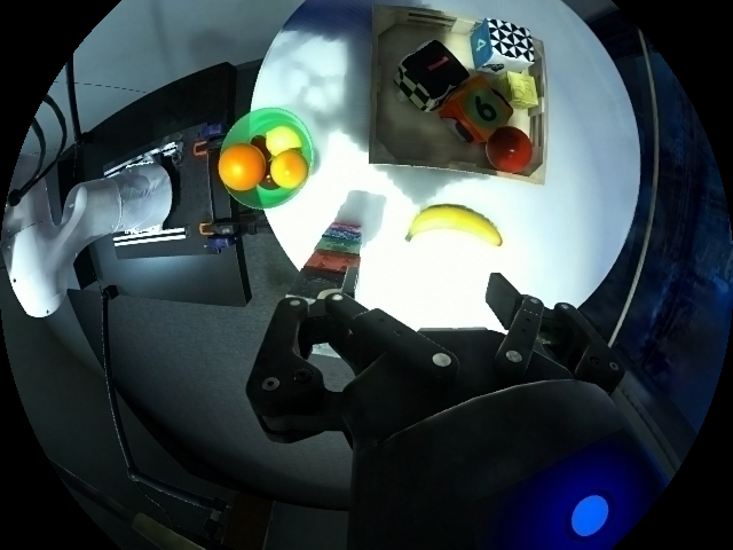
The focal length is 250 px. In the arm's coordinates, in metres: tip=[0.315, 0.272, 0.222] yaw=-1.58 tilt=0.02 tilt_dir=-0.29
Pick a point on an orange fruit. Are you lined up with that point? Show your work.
Orange fruit: at (237, 172)
Spot straight below the gripper: (393, 210)
Error right in the image ≈ -0.217 m
Error up in the image ≈ 0.074 m
Image right, in the arm's axes = (cos(yaw), sin(yaw)) = (cos(-1.58), sin(-1.58)) = (-0.009, -1.000)
Image up, in the arm's axes = (-sin(yaw), cos(yaw)) = (1.000, -0.009)
Move = error right · image right + error up · image up = -0.217 · (-0.009, -1.000) + 0.074 · (1.000, -0.009) = (0.076, 0.216) m
Goal = tip + move = (0.315, 0.272) + (0.076, 0.216) = (0.391, 0.488) m
Distance to move = √(0.076² + 0.216²) = 0.229 m
Lined up (within 0.02 m)? 0.229 ≥ 0.02, so no
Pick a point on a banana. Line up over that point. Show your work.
Banana: at (463, 219)
Spot straight below the gripper: (393, 210)
Error right in the image ≈ 0.110 m
Error up in the image ≈ -0.002 m
Image right, in the arm's axes = (cos(yaw), sin(yaw)) = (cos(-1.58), sin(-1.58)) = (-0.009, -1.000)
Image up, in the arm's axes = (-sin(yaw), cos(yaw)) = (1.000, -0.009)
Move = error right · image right + error up · image up = 0.110 · (-0.009, -1.000) + (-0.002) · (1.000, -0.009) = (-0.003, -0.110) m
Goal = tip + move = (0.315, 0.272) + (-0.003, -0.110) = (0.312, 0.162) m
Distance to move = √((-0.003)² + (-0.110)²) = 0.110 m
Lined up to begin with (within 0.02 m)? 0.110 ≥ 0.02, so no
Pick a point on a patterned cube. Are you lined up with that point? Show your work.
Patterned cube: at (502, 52)
Spot straight below the gripper: (393, 210)
Error right in the image ≈ 0.151 m
Error up in the image ≈ 0.277 m
Image right, in the arm's axes = (cos(yaw), sin(yaw)) = (cos(-1.58), sin(-1.58)) = (-0.009, -1.000)
Image up, in the arm's axes = (-sin(yaw), cos(yaw)) = (1.000, -0.009)
Move = error right · image right + error up · image up = 0.151 · (-0.009, -1.000) + 0.277 · (1.000, -0.009) = (0.276, -0.153) m
Goal = tip + move = (0.315, 0.272) + (0.276, -0.153) = (0.591, 0.119) m
Distance to move = √(0.276² + (-0.153)²) = 0.316 m
Lined up (within 0.02 m)? 0.316 ≥ 0.02, so no
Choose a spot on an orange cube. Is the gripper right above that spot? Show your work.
Orange cube: at (460, 110)
Spot straight below the gripper: (393, 210)
Error right in the image ≈ 0.083 m
Error up in the image ≈ 0.164 m
Image right, in the arm's axes = (cos(yaw), sin(yaw)) = (cos(-1.58), sin(-1.58)) = (-0.009, -1.000)
Image up, in the arm's axes = (-sin(yaw), cos(yaw)) = (1.000, -0.009)
Move = error right · image right + error up · image up = 0.083 · (-0.009, -1.000) + 0.164 · (1.000, -0.009) = (0.163, -0.084) m
Goal = tip + move = (0.315, 0.272) + (0.163, -0.084) = (0.478, 0.188) m
Distance to move = √(0.163² + (-0.084)²) = 0.183 m
Lined up (within 0.02 m)? 0.183 ≥ 0.02, so no
